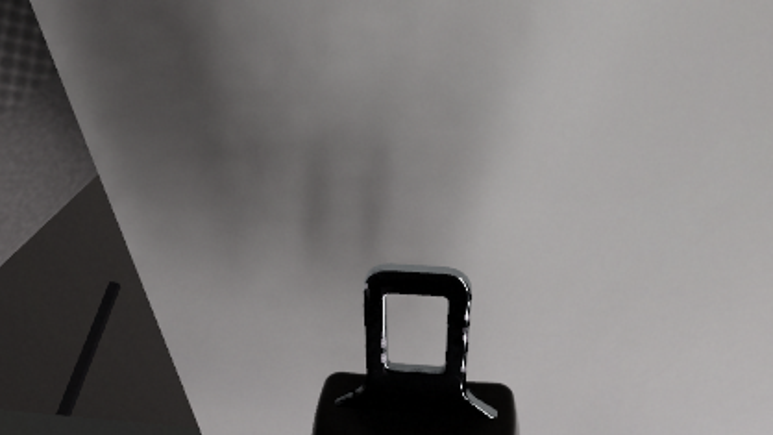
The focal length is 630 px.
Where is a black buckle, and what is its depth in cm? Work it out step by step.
Pixel: (413, 428)
Edge pixels: (316, 408), (519, 423)
Apparent size = √((519 − 316)² + (423 − 408)²) = 204 px
Real size ≈ 4.7 cm
Distance = focal length × real size / apparent size = 630 × 4.7 / 204 = 14.5 cm
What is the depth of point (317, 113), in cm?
15.9
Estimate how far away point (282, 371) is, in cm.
28.8
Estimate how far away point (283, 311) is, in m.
0.243
